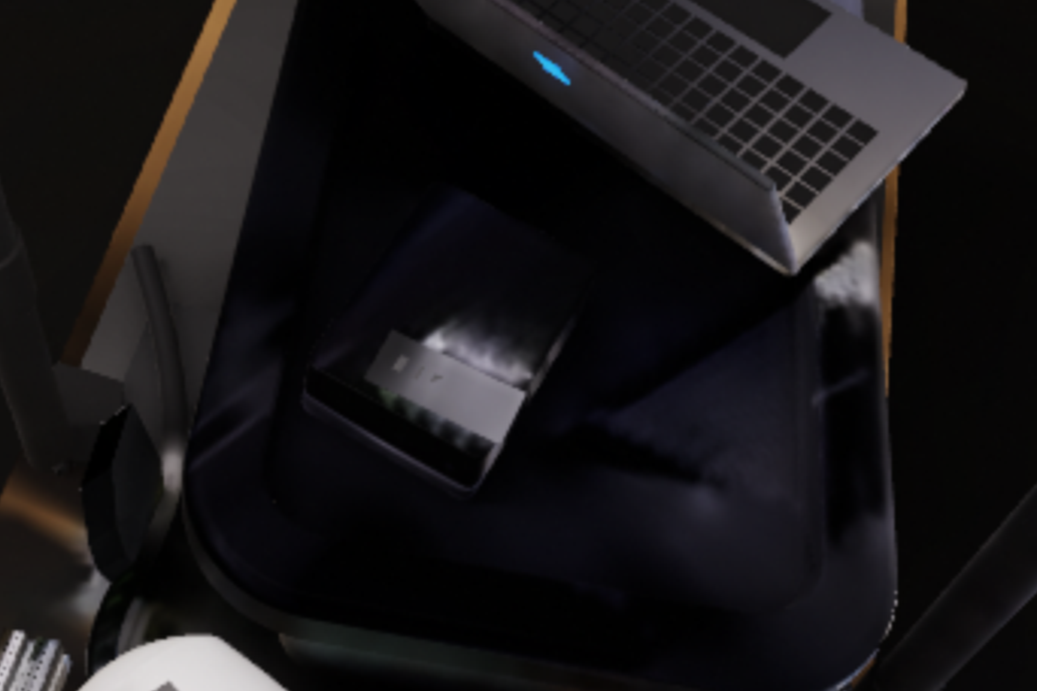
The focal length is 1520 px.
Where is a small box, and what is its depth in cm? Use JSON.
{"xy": [410, 395], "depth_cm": 83.0}
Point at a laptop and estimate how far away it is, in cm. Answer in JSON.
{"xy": [650, 28], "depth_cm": 105.0}
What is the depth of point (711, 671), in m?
0.791
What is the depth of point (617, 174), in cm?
100.6
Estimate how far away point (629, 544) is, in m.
0.851
